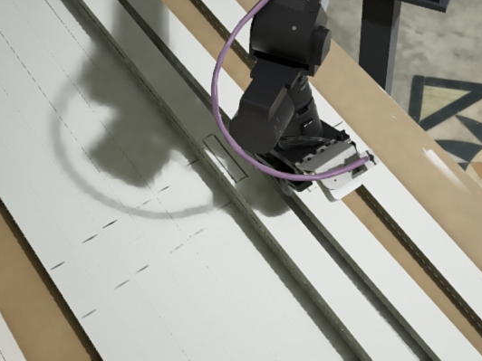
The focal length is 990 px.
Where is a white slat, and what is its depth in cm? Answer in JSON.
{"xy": [120, 236], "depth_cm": 127.3}
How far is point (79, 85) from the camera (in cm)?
141.4
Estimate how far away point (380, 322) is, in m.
1.16
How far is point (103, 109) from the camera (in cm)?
138.8
